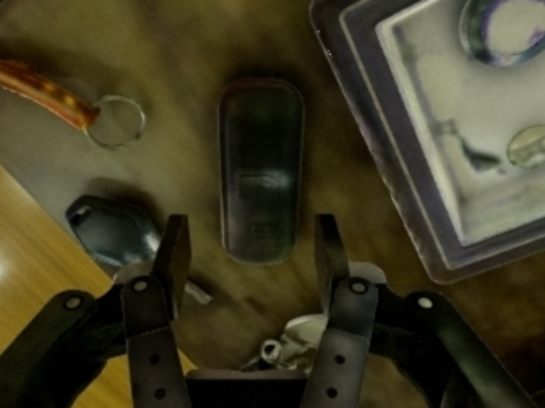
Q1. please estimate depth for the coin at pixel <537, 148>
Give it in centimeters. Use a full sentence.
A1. The z-distance from the camera to the coin at pixel <537, 148> is 18.5 centimeters.

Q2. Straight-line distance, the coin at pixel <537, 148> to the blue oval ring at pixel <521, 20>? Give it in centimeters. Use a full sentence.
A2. distance from the coin at pixel <537, 148> to the blue oval ring at pixel <521, 20> is roughly 6.2 centimeters

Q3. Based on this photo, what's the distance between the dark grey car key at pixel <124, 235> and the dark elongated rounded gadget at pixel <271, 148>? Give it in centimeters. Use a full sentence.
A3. Between the dark grey car key at pixel <124, 235> and the dark elongated rounded gadget at pixel <271, 148>, the distance is 8.4 centimeters.

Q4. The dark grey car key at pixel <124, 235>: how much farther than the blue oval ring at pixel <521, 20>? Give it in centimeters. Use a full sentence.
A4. Along the optical axis, the dark grey car key at pixel <124, 235> is offset behind the blue oval ring at pixel <521, 20> by 5.3 centimeters.

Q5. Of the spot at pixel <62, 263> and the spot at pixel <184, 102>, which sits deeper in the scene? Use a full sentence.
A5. Between the spot at pixel <62, 263> and the spot at pixel <184, 102>, the greater distance from the camera belongs to the spot at pixel <62, 263>.

